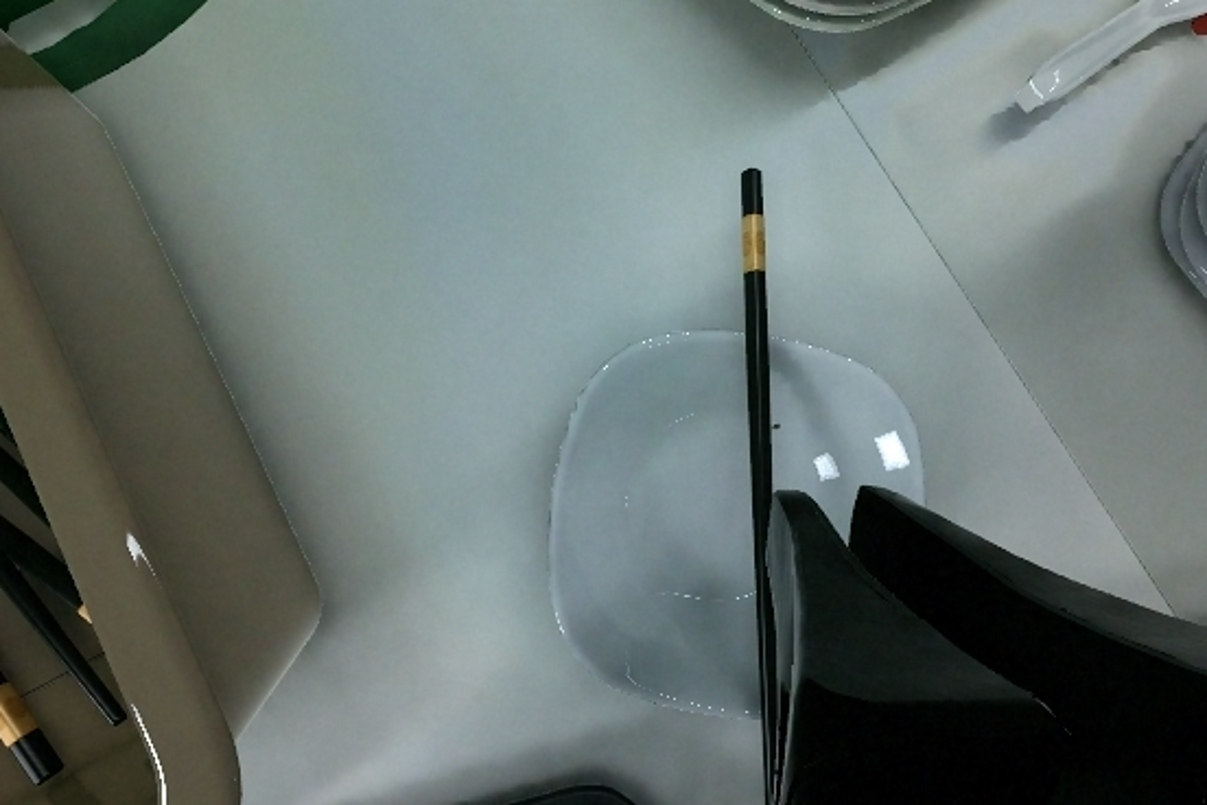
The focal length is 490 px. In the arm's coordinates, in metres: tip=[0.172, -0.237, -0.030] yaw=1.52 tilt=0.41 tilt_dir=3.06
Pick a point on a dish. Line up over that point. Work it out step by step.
Dish: at (1205, 261)
Going straight down, the gripper lands at: (770, 493)
Gap right in the image: about 0.186 m
Gap up in the image: about 0.087 m
Image right, in the arm's axes = (cos(yaw), sin(yaw)) = (cos(1.52), sin(1.52)) = (0.051, 0.999)
Image up, in the arm's axes = (-sin(yaw), cos(yaw)) = (-0.999, 0.051)
Move = gap right * image right + gap up * image up = 0.186 * (0.051, 0.999) + 0.087 * (-0.999, 0.051) = (-0.077, 0.190) m
Goal = tip + move = (0.172, -0.237) + (-0.077, 0.190) = (0.095, -0.047) m
Length of the move = sqrt((-0.077)^2 + 0.190^2) = 0.205 m
Lined up to begin with (within 0.02 m)? 0.205 >= 0.02, so no
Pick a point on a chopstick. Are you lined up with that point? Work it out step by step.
Chopstick: at (42, 624)
Going straight down, the gripper lands at: (770, 493)
Gap right in the image: about -0.249 m
Gap up in the image: about -0.046 m
Image right, in the arm's axes = (cos(yaw), sin(yaw)) = (cos(1.52), sin(1.52)) = (0.051, 0.999)
Image up, in the arm's axes = (-sin(yaw), cos(yaw)) = (-0.999, 0.051)
Move = gap right * image right + gap up * image up = -0.249 * (0.051, 0.999) + (-0.046) * (-0.999, 0.051) = (0.033, -0.251) m
Goal = tip + move = (0.172, -0.237) + (0.033, -0.251) = (0.205, -0.488) m
Length of the move = sqrt(0.033^2 + (-0.251)^2) = 0.253 m
Lined up (within 0.02 m)? 0.253 >= 0.02, so no
